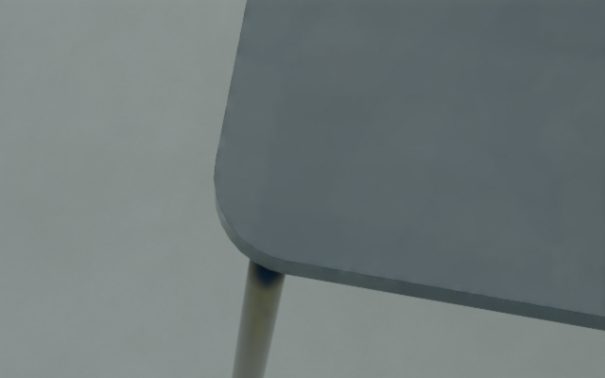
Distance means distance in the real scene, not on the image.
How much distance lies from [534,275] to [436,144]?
0.074 metres

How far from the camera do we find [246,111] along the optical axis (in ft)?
2.899

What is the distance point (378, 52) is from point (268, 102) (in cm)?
5.6

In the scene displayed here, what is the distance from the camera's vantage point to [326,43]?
35.21 inches

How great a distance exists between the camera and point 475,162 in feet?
2.889

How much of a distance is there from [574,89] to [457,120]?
0.057 m

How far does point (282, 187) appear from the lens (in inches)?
34.40

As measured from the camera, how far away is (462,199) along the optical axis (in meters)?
0.875

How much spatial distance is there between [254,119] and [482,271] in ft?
0.406

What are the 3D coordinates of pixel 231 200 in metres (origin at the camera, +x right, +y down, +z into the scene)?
(-0.032, 0.005, 0.871)

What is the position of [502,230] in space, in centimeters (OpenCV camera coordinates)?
(9.0, 1.8, 87.2)

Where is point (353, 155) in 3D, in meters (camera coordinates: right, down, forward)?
(0.023, -0.015, 0.879)

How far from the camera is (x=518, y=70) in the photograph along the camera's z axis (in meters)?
0.894

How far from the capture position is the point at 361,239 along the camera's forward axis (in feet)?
2.848

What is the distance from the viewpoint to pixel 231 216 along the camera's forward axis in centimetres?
86.9

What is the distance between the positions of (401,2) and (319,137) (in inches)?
3.01

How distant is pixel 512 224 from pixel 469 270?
3.0cm

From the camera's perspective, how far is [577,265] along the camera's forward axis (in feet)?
2.850
